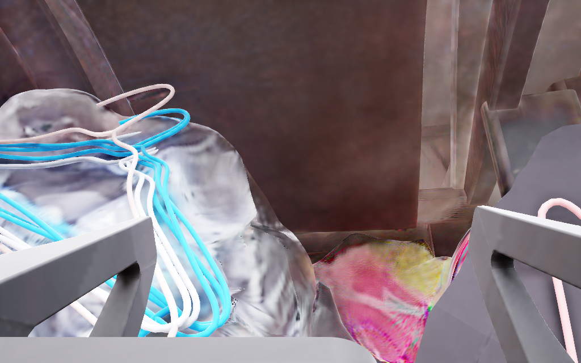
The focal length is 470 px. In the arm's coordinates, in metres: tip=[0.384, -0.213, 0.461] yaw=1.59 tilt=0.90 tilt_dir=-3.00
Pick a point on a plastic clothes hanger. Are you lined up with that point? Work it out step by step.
Plastic clothes hanger: pixel (50, 135)
Going straight down, the gripper lands at: (351, 361)
Error right in the image ≈ -0.275 m
Error up in the image ≈ 0.192 m
Image right, in the arm's axes = (cos(yaw), sin(yaw)) = (cos(1.59), sin(1.59)) = (-0.019, 1.000)
Image up, in the arm's axes = (-sin(yaw), cos(yaw)) = (-1.000, -0.019)
Move = error right × image right + error up × image up = -0.275 × (-0.019, 1.000) + 0.192 × (-1.000, -0.019) = (-0.187, -0.279) m
New position = tip + move = (0.384, -0.213) + (-0.187, -0.279) = (0.197, -0.492) m
Length of the move = √((-0.187)² + (-0.279)²) = 0.336 m
Lined up (within 0.02 m)? 0.336 ≥ 0.02, so no
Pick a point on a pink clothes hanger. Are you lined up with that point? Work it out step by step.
Pink clothes hanger: pixel (566, 336)
Going straight down, the gripper lands at: (351, 361)
Error right in the image ≈ 0.147 m
Error up in the image ≈ -0.001 m
Image right, in the arm's axes = (cos(yaw), sin(yaw)) = (cos(1.59), sin(1.59)) = (-0.019, 1.000)
Image up, in the arm's axes = (-sin(yaw), cos(yaw)) = (-1.000, -0.019)
Move = error right × image right + error up × image up = 0.147 × (-0.019, 1.000) + (-0.001) × (-1.000, -0.019) = (-0.002, 0.147) m
New position = tip + move = (0.384, -0.213) + (-0.002, 0.147) = (0.382, -0.066) m
Length of the move = √((-0.002)² + 0.147²) = 0.147 m
Lined up (within 0.02 m)? 0.147 ≥ 0.02, so no
